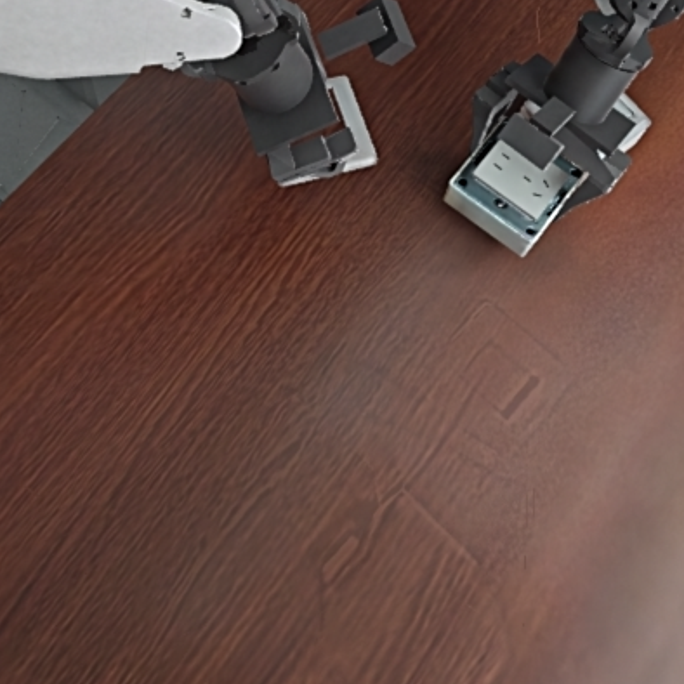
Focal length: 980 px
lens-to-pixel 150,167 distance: 858 mm
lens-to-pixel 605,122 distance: 759 mm
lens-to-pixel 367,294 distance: 840 mm
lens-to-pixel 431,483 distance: 796 mm
